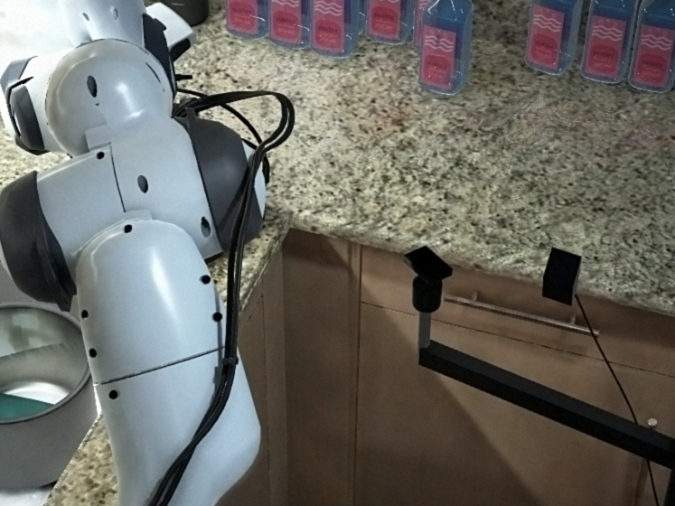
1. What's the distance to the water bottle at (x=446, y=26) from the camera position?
Seen from the camera, the water bottle at (x=446, y=26) lies at a depth of 2.07 meters.
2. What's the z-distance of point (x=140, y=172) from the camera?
Along the camera's viewing axis, point (x=140, y=172) is 1.19 meters out.
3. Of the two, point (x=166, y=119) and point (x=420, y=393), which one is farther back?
When point (x=166, y=119) and point (x=420, y=393) are compared by camera distance, the farther is point (x=420, y=393).
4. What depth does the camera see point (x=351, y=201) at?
The distance from the camera to point (x=351, y=201) is 1.99 meters.
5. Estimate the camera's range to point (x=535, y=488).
Looking through the camera, point (x=535, y=488) is about 2.21 meters away.
